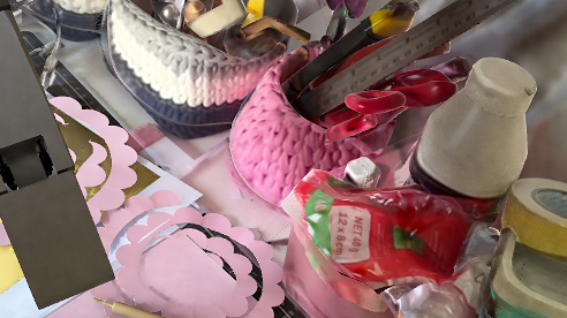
**Give me the range from the camera to the wooden quilling stick located at 127,311. In cm, please. Number only.**
54.9

**Depth check: which is nearer the camera, the white bottle located at 454,146 or the pink spiral paper flower located at 118,151?**
white bottle

**Find the real distance, not the image one, between the steel ruler located at 383,59 and the wooden quilling stick located at 127,311. In cm, please. Number only.**
23.5

